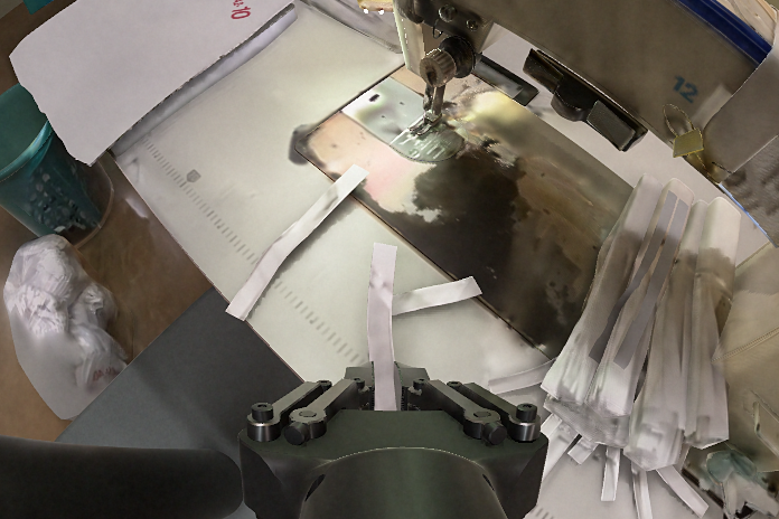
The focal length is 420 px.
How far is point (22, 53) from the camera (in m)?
0.38
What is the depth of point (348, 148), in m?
0.33
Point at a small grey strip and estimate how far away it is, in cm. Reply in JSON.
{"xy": [665, 262], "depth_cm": 24.1}
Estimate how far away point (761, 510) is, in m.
0.19
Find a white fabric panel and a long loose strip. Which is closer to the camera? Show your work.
White fabric panel: pixel (140, 27), depth: about 38.3 cm
Long loose strip: pixel (300, 233), depth: about 28.5 cm
Depths: 28.5 < 38.3
Closer to the camera: long loose strip
